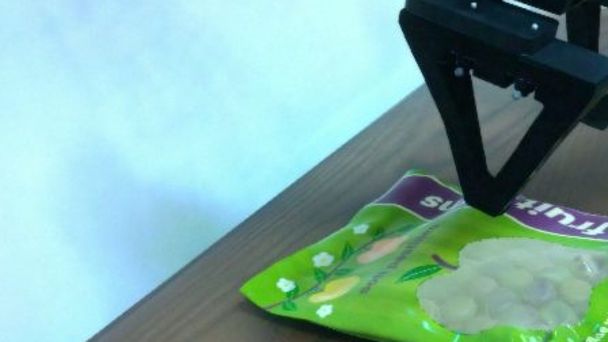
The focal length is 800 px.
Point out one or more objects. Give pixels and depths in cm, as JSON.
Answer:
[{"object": "green gummy bag", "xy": [388, 263], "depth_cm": 37.3}]

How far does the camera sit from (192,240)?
0.56 meters

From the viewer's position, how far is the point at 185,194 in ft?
1.82

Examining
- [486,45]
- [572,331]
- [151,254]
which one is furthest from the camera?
[151,254]

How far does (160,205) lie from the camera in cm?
53.4

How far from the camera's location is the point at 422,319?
32.5 centimetres

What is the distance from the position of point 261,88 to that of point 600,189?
27.5cm

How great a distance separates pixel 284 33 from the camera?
0.65m

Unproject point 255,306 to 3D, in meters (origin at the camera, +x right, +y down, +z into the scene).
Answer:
(-0.024, 0.068, 0.399)

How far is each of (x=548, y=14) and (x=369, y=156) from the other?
17.79 inches

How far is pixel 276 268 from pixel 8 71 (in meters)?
0.18

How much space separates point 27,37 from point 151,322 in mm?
170

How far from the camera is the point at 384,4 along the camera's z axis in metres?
0.80

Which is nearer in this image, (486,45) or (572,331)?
(486,45)

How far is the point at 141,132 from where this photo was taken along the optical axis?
0.52 meters

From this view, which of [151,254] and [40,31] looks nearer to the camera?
[40,31]

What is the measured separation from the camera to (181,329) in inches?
15.35

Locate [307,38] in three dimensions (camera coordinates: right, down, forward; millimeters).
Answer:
(3, -111, 683)
